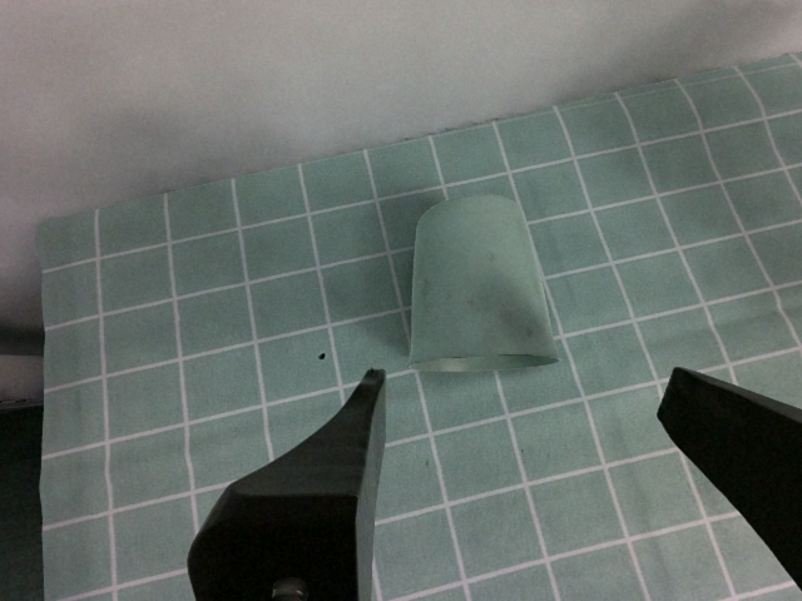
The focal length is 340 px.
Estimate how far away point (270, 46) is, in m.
0.160
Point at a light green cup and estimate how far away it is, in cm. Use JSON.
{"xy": [454, 259], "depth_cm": 15.7}
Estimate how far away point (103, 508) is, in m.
0.195
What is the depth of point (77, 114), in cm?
16.9
